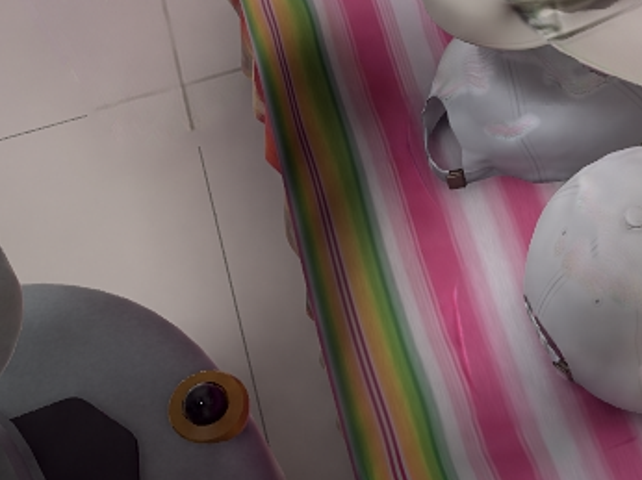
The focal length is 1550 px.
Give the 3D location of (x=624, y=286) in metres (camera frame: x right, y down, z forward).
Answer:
(0.190, 0.029, 0.976)

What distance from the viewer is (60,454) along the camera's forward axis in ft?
4.397

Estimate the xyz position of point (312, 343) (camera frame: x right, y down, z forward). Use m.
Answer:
(-0.009, 0.113, 1.695)

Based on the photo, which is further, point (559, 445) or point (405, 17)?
point (405, 17)

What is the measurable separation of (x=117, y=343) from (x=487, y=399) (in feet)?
1.442

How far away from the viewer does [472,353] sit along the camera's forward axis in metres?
1.095

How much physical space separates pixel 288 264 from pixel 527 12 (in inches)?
31.36

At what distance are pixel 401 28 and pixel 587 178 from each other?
29.8 centimetres

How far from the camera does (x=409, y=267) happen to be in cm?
114.3

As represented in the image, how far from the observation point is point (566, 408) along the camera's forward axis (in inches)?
41.66

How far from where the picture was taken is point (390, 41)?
126.1 cm

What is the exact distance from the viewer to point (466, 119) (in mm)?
1144

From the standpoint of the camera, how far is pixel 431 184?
3.864ft

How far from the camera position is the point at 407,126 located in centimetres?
121.1

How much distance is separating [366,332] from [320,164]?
0.160 m

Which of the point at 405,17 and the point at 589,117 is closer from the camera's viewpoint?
the point at 589,117

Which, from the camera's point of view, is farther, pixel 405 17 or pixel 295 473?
pixel 295 473
